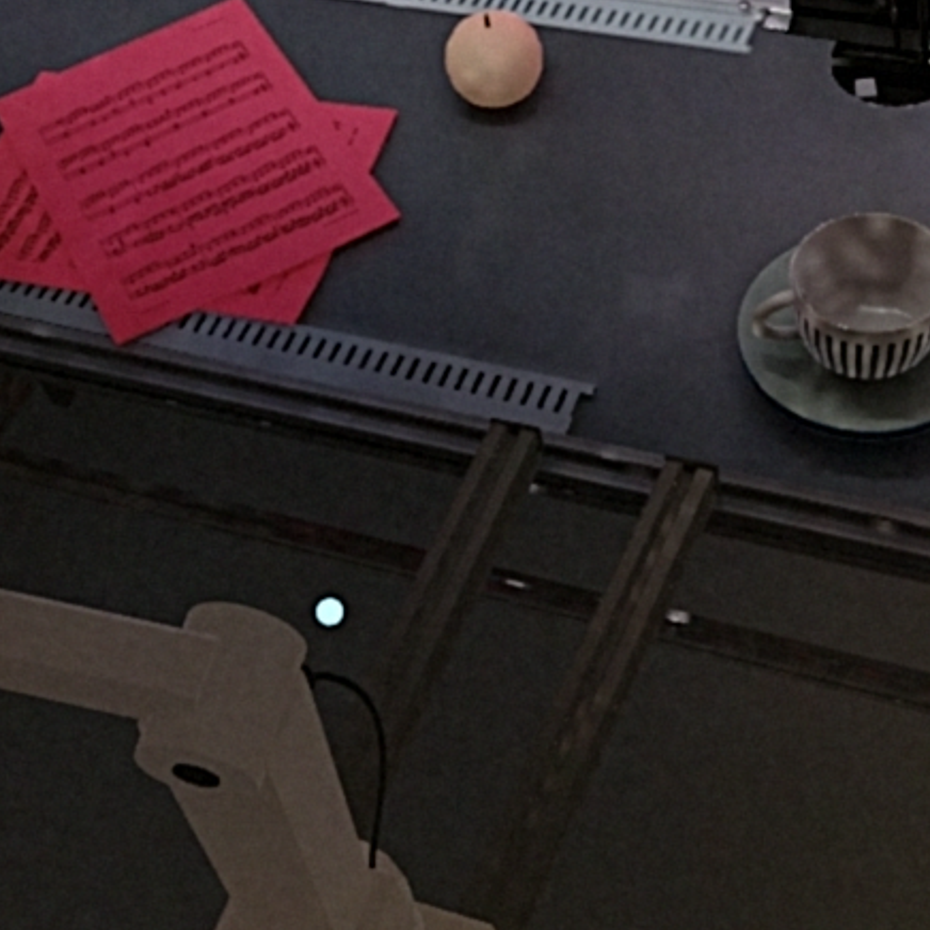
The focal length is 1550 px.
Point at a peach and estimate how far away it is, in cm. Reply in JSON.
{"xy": [485, 56], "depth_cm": 108.2}
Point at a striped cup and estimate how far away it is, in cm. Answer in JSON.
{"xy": [847, 308], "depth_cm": 95.7}
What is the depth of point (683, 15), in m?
1.161
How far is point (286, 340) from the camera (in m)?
1.016
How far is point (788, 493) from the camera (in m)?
0.896
